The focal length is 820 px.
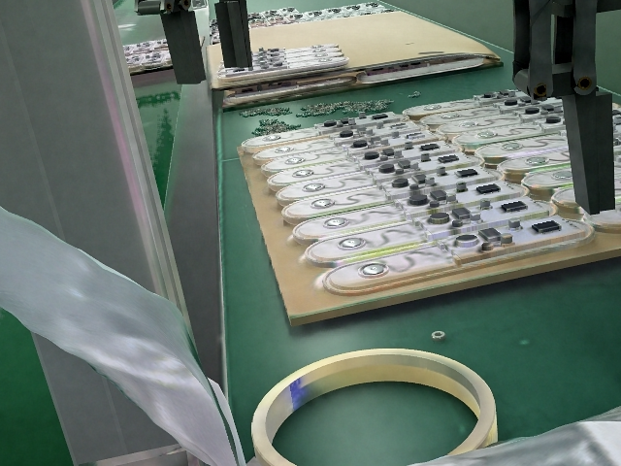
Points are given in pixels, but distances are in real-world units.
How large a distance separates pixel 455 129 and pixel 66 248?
1.710 ft

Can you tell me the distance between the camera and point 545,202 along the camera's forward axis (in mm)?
471

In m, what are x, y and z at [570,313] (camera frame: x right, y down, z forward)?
(0.117, 0.036, 0.372)

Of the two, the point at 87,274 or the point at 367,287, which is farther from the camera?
the point at 367,287

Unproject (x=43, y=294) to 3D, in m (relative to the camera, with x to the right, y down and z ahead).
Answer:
(-0.058, 0.013, 0.179)

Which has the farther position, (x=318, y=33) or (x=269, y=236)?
(x=318, y=33)

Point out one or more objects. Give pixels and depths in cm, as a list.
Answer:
- white rounded slab (239, 77): 88.3 cm

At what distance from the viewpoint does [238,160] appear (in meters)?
0.696

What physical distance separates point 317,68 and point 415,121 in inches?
7.99

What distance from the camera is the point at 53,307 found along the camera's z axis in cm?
18.1

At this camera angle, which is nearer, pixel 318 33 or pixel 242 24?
pixel 242 24

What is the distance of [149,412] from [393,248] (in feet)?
0.815

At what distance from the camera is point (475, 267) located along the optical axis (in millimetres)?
404

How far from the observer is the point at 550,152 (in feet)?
1.827

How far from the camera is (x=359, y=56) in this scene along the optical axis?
0.948 m

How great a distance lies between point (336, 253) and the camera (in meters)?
0.442

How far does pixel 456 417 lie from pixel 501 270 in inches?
4.39

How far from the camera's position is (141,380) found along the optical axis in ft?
0.646
